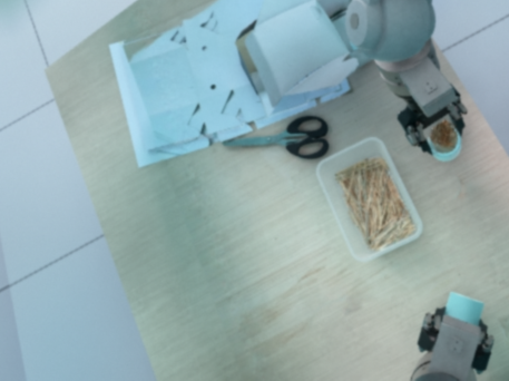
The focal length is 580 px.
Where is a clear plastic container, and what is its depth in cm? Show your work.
Location: (364, 148)
Edges: (343, 149), (392, 249)
Apparent size = √((392 - 343)² + (249 - 149)²) = 111 px
Real size ≈ 17.9 cm
Distance = focal length × real size / apparent size = 580 × 17.9 / 111 = 93.5 cm
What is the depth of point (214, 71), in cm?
109.9
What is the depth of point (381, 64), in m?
0.73
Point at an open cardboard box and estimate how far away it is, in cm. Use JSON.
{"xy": [306, 35], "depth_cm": 98.6}
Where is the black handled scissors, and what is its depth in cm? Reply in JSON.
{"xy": [291, 144], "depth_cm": 103.4}
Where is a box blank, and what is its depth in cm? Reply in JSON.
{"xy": [192, 77], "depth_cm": 110.8}
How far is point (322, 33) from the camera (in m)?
0.99
